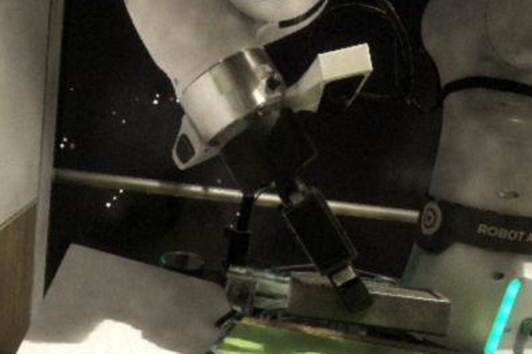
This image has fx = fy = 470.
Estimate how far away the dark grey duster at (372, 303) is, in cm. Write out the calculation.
True size ≈ 12.6 cm
Edges: (288, 293), (451, 314)
Size in pixels = √((451 − 288)² + (314 − 293)²) = 164 px
Distance = focal length × true size / size in pixels = 470 × 12.6 / 164 = 36.1 cm
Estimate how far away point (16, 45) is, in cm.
78.4
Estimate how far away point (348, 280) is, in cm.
37.5
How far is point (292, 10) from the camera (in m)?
0.367
